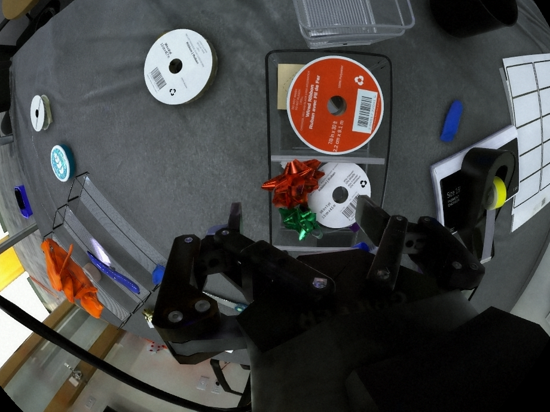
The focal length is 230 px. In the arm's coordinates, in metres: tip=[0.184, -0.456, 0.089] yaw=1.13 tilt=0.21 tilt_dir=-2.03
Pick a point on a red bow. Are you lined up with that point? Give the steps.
Red bow: pixel (289, 192)
Going straight down, the gripper lands at: (299, 178)
Offset right in the image ≈ -0.009 m
Offset up in the image ≈ -0.010 m
Image right, in the arm's axes = (cos(yaw), sin(yaw)) = (cos(1.13), sin(1.13)) = (0.427, 0.904)
Image up, in the arm's axes = (-sin(yaw), cos(yaw)) = (-0.904, 0.427)
Move = offset right × image right + offset up × image up = -0.009 × (0.427, 0.904) + (-0.010) × (-0.904, 0.427) = (0.005, -0.012) m
Target = tip + move = (0.184, -0.456) + (0.005, -0.012) = (0.189, -0.468) m
Distance to move = √(0.005² + (-0.012)²) = 0.013 m
Lined up (within 0.02 m)? 0.013 < 0.02, so yes
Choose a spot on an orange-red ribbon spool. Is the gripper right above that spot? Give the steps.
Orange-red ribbon spool: pixel (355, 116)
Going straight down, the gripper lands at: (299, 178)
Offset right in the image ≈ 0.056 m
Offset up in the image ≈ 0.065 m
Image right, in the arm's axes = (cos(yaw), sin(yaw)) = (cos(1.13), sin(1.13)) = (0.427, 0.904)
Image up, in the arm's axes = (-sin(yaw), cos(yaw)) = (-0.904, 0.427)
Move = offset right × image right + offset up × image up = 0.056 × (0.427, 0.904) + 0.065 × (-0.904, 0.427) = (-0.035, 0.078) m
Target = tip + move = (0.184, -0.456) + (-0.035, 0.078) = (0.149, -0.378) m
Distance to move = √((-0.035)² + 0.078²) = 0.085 m
Lined up (within 0.02 m)? 0.085 ≥ 0.02, so no
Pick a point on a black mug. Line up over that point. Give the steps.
Black mug: pixel (448, 10)
Going straight down, the gripper lands at: (299, 178)
Offset right in the image ≈ 0.182 m
Offset up in the image ≈ 0.207 m
Image right, in the arm's axes = (cos(yaw), sin(yaw)) = (cos(1.13), sin(1.13)) = (0.427, 0.904)
Image up, in the arm's axes = (-sin(yaw), cos(yaw)) = (-0.904, 0.427)
Move = offset right × image right + offset up × image up = 0.182 × (0.427, 0.904) + 0.207 × (-0.904, 0.427) = (-0.109, 0.253) m
Target = tip + move = (0.184, -0.456) + (-0.109, 0.253) = (0.075, -0.203) m
Distance to move = √((-0.109)² + 0.253²) = 0.275 m
Lined up before the move (within 0.02 m)? 0.275 ≥ 0.02, so no
